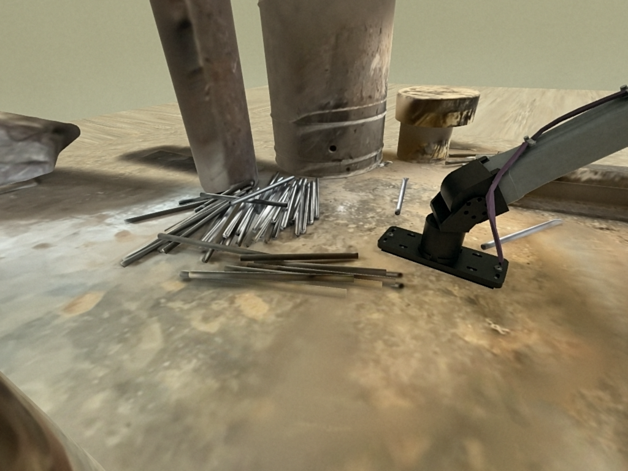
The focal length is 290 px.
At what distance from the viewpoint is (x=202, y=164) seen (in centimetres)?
69.7

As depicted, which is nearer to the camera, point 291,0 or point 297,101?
point 291,0

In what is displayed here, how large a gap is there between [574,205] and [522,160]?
36.2 centimetres

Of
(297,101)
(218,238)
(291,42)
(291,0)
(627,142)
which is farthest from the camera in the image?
(297,101)

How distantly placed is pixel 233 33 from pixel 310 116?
0.775 ft

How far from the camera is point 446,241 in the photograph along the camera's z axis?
1.448 feet

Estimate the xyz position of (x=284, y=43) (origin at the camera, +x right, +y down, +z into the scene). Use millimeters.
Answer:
(-69, -443, 665)

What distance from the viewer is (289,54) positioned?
0.67 m

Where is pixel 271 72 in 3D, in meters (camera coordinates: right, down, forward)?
(-0.108, -0.419, 0.737)

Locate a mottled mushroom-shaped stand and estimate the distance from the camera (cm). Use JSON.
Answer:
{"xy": [419, 131], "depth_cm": 82.9}

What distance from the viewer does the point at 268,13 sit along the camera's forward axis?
66.2 centimetres

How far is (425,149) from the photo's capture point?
2.784 ft

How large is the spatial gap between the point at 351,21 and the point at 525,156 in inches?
18.72

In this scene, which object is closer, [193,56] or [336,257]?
[336,257]

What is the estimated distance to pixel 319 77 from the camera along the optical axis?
2.209 ft

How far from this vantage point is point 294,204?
0.64 metres

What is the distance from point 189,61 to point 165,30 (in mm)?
64

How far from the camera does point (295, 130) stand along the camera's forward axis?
2.500ft
